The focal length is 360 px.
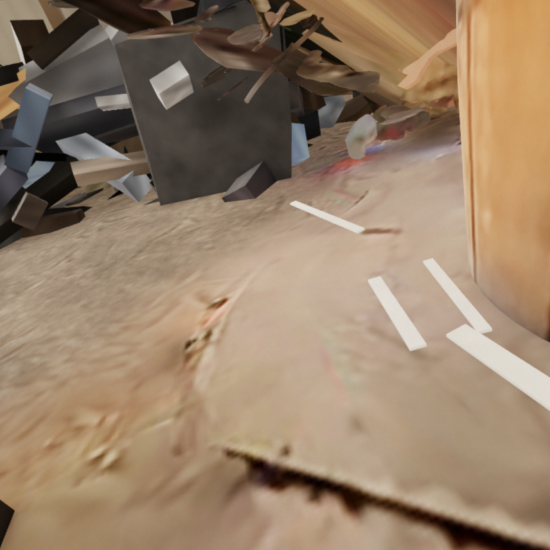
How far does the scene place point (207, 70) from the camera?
2.162 feet

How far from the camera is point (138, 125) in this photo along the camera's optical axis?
2.409ft

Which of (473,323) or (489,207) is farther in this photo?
(473,323)

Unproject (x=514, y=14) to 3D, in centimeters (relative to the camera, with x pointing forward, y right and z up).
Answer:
(16.7, 10.8, 11.7)

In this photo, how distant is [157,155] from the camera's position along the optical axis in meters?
0.758

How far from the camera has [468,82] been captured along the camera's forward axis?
220mm

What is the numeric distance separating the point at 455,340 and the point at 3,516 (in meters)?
0.317

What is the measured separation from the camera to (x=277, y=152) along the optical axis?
689mm

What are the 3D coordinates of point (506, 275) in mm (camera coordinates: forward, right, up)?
(236, 153, -1)

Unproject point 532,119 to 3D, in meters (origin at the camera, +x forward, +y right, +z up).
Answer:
(0.176, 0.124, 0.074)

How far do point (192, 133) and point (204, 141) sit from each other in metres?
0.025

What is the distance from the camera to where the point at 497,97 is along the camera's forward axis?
0.192 meters

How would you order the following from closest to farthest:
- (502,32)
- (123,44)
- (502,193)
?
1. (502,32)
2. (502,193)
3. (123,44)

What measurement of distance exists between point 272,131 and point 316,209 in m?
0.227

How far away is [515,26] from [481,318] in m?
0.172

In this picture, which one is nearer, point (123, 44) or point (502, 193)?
point (502, 193)

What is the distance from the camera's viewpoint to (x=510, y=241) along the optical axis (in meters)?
0.221

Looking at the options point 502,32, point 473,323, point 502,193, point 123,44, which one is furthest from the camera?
point 123,44

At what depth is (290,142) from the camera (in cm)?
67.2

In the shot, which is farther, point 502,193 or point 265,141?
point 265,141

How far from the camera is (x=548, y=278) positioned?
0.203 m

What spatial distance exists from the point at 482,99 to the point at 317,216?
30.9 cm

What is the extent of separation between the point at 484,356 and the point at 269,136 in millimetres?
560
